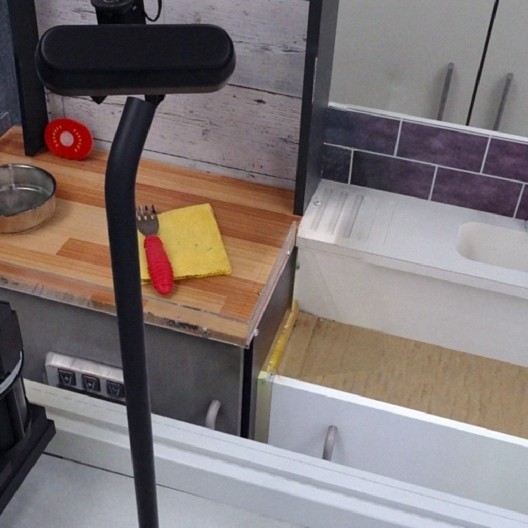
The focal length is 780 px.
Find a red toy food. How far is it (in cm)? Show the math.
Position in the image: (60, 132)
Endpoints: (45, 130), (92, 146)
Size in the image = √((92 − 45)² + (146 − 130)²) = 50 px
Physical size ≈ 6.1 cm
Depth = focal length × physical size / size in the image = 780 × 6.1 / 50 = 95.2 cm
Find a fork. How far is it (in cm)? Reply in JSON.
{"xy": [161, 285], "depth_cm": 75.9}
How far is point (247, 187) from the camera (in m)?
0.917
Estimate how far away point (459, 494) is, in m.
0.872
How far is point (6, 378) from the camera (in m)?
0.536
